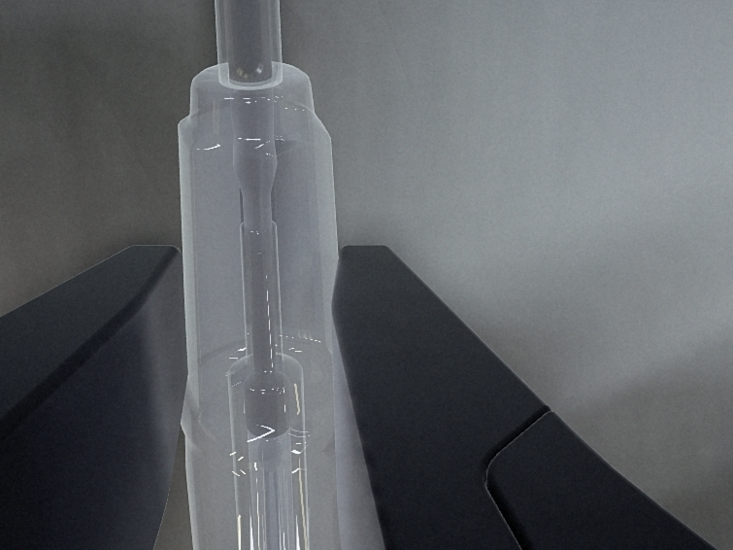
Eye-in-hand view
**Who's closer to the camera, the surface at column 422, row 506 or the surface at column 139, row 538?**
The surface at column 422, row 506

**Where along the depth axis is the surface at column 68, row 332, counting from the camera?**
70 mm

**How far from the camera would you say the surface at column 53, row 499 is?**
64 mm

**Tell me the distance between the camera and the surface at column 39, row 319.**
73 mm

**distance camera the surface at column 383, row 338**
69 mm

**Report the depth value at the surface at column 356, row 509.**
63 mm

